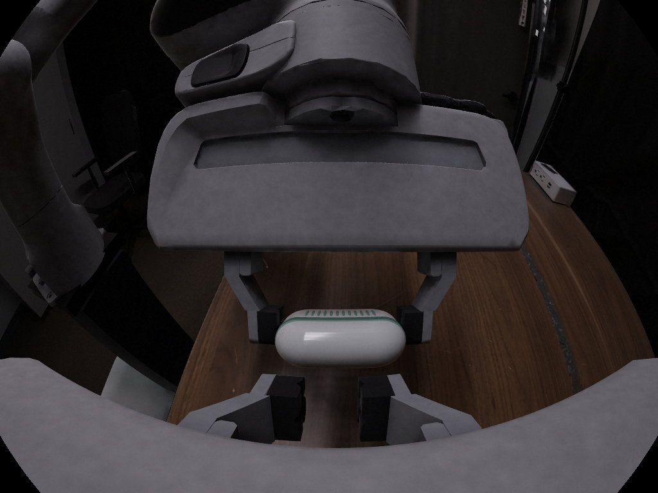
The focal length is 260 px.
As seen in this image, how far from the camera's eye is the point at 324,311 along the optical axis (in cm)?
13.1

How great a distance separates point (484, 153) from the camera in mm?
109

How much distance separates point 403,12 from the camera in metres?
1.084

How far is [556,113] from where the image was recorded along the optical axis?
0.531 meters

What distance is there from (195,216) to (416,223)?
3.95 inches

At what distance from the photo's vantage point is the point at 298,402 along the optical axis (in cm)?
6.7

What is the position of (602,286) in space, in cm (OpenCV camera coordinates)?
(49.6, 7.3, 28.4)

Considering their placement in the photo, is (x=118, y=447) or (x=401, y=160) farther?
(x=401, y=160)

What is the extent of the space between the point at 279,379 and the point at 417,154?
0.358 ft

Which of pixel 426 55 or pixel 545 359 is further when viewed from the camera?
pixel 426 55

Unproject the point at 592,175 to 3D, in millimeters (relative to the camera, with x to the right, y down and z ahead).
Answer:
(659, -178, 399)

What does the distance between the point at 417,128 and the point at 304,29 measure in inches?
2.78

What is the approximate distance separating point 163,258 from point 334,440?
1821 mm

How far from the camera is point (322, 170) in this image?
0.110 metres

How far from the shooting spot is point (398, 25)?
0.097 m

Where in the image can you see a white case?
[304,338]

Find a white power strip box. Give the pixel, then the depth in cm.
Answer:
(549, 185), 47.9 cm

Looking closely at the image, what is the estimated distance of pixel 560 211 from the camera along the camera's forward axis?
1.458ft

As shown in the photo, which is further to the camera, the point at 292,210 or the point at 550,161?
the point at 550,161
